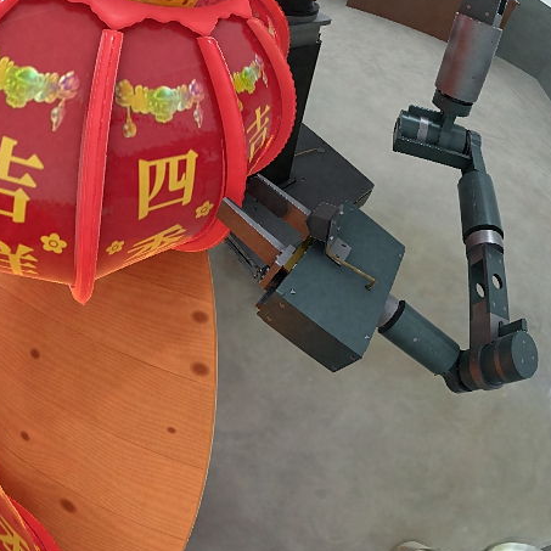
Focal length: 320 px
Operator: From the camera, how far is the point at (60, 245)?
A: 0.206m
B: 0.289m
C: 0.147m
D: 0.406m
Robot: A
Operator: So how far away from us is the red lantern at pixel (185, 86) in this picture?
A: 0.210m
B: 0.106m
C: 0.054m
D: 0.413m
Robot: A
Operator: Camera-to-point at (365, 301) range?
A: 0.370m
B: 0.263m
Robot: B
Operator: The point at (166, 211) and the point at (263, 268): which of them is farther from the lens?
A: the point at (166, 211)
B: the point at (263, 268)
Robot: B
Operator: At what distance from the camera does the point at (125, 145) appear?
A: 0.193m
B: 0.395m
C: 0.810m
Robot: A
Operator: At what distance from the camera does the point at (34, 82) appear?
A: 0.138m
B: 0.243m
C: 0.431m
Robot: A
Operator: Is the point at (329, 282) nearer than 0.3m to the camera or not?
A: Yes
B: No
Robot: A
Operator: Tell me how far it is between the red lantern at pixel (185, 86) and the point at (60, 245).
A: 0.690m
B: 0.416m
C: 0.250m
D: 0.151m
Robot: D
